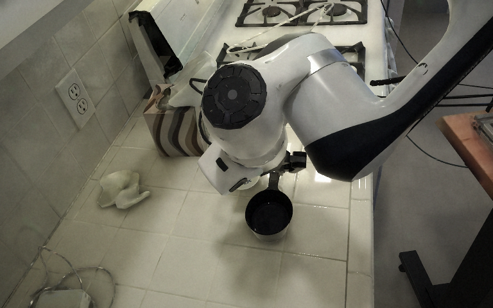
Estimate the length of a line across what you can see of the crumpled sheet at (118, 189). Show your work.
Physical size ≈ 9.5 cm
Edges: (97, 201), (138, 180)
Size in the image = sqrt((138 - 97)^2 + (201 - 180)^2) = 46 px
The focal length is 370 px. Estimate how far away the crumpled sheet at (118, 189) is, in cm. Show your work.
Depth = focal length * physical size / size in the image = 370 * 9.5 / 46 = 76.4 cm
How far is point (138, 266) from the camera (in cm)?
67.1
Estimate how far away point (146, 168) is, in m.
0.846
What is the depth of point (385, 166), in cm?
195.2
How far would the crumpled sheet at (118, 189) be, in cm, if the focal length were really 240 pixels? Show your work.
Depth = focal length * physical size / size in the image = 240 * 9.5 / 46 = 49.6 cm
